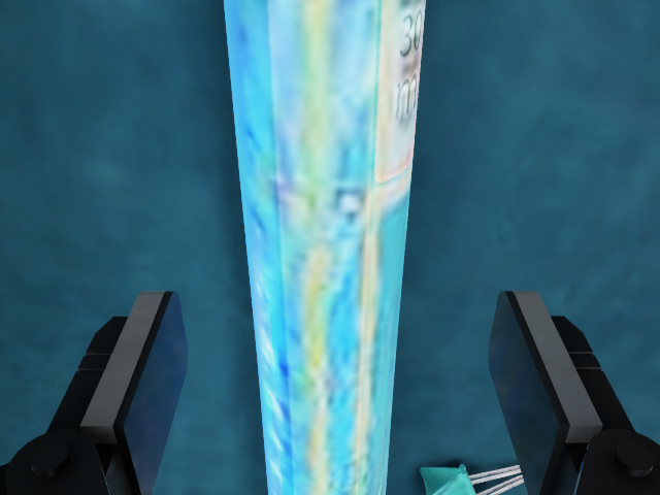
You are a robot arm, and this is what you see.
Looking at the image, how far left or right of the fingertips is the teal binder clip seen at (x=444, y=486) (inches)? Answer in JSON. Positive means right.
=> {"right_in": 1.9}
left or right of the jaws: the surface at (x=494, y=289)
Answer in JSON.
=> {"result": "right"}
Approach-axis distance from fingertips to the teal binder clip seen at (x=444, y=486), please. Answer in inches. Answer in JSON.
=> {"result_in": 2.5}
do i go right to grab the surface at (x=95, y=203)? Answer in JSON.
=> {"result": false}
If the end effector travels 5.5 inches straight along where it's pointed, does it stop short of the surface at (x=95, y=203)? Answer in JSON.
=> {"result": false}
